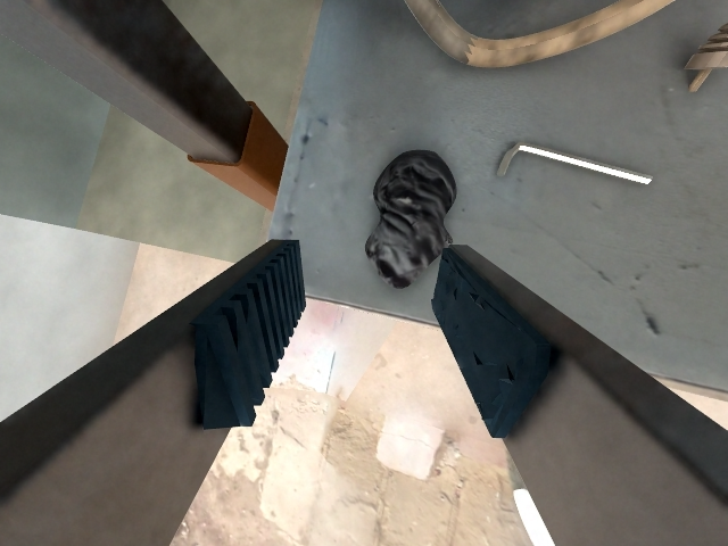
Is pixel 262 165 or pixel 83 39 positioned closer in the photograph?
pixel 83 39

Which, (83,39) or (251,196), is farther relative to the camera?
(251,196)

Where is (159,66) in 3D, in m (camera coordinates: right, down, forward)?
(-0.271, -0.274, 0.288)

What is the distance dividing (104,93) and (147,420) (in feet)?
1.700

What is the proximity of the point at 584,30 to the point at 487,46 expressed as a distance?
0.075 metres

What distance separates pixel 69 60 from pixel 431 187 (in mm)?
449

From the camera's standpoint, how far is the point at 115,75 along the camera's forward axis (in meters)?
0.266

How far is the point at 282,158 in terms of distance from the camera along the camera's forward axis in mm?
546

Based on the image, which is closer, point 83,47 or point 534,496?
point 534,496

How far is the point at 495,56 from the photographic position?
21.4 cm

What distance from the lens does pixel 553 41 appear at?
0.198 meters

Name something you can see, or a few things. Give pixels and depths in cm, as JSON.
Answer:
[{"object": "black rag", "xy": [420, 182], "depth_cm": 19.9}]

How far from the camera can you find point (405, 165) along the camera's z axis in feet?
0.662

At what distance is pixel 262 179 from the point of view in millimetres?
495

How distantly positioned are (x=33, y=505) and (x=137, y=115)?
53.7cm

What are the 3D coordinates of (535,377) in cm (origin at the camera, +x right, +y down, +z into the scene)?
(2.4, 1.5, 3.1)

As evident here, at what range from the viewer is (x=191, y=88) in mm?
329

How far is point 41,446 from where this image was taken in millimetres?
17
